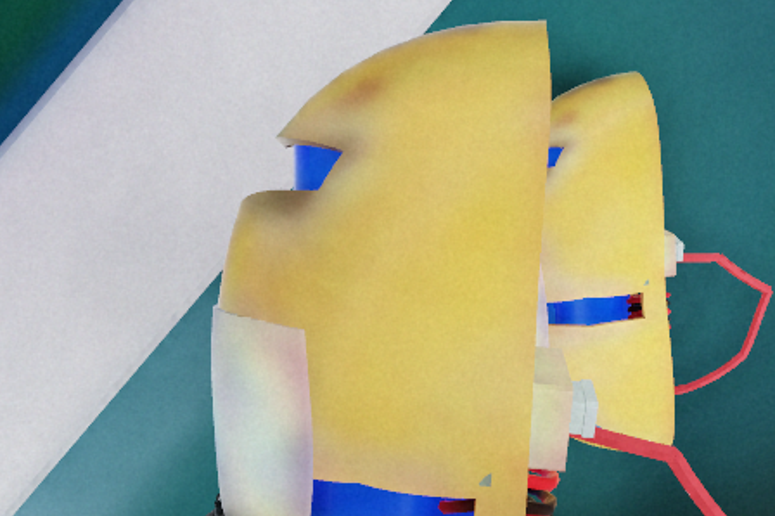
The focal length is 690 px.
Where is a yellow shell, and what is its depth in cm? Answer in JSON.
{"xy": [355, 487], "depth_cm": 7.4}
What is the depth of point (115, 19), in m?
0.14
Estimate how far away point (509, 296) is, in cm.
6.2
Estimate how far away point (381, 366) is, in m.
0.07
